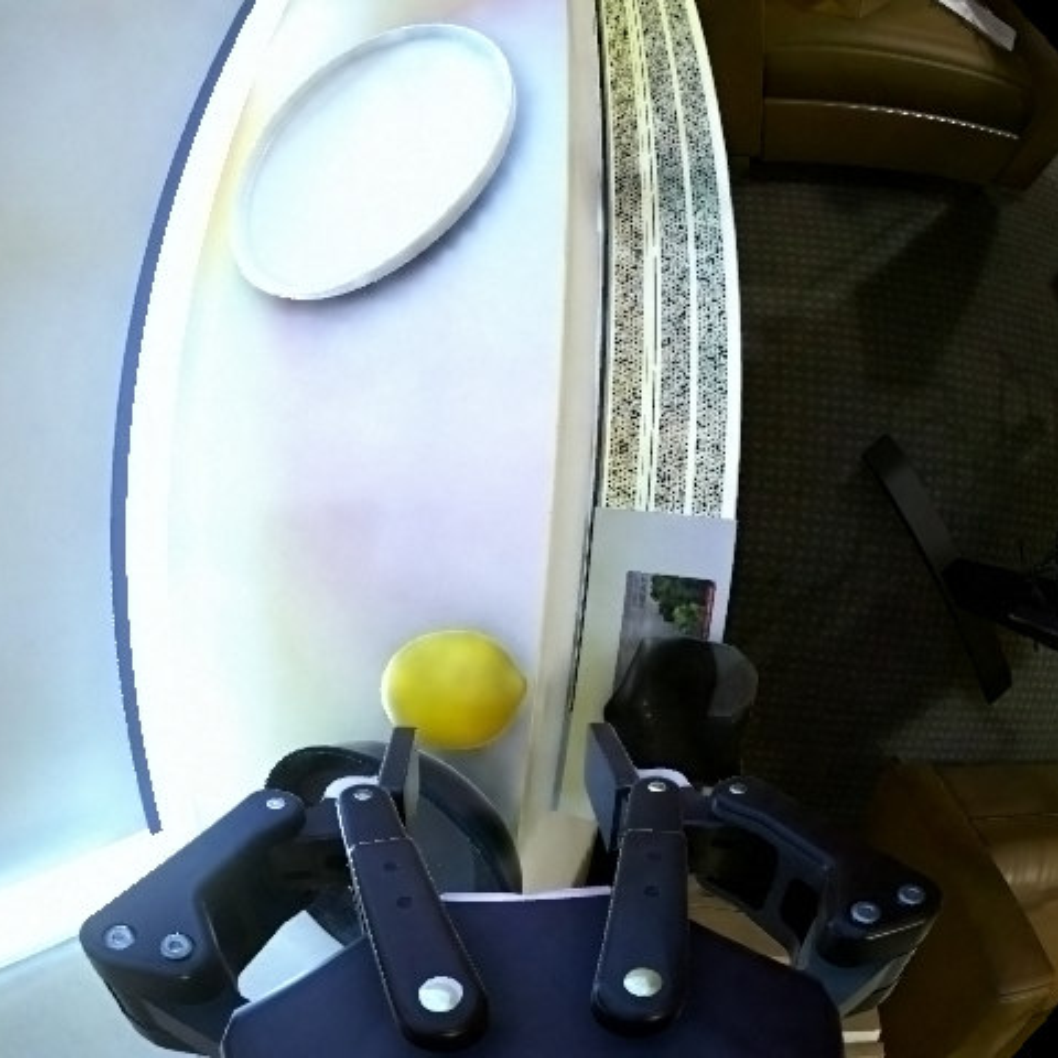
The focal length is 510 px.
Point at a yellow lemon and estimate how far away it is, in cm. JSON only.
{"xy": [466, 704], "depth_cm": 23.2}
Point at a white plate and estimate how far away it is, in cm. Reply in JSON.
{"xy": [362, 131], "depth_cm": 30.9}
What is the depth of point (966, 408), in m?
0.70
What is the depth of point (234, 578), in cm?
38.0
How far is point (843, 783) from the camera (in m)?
0.83
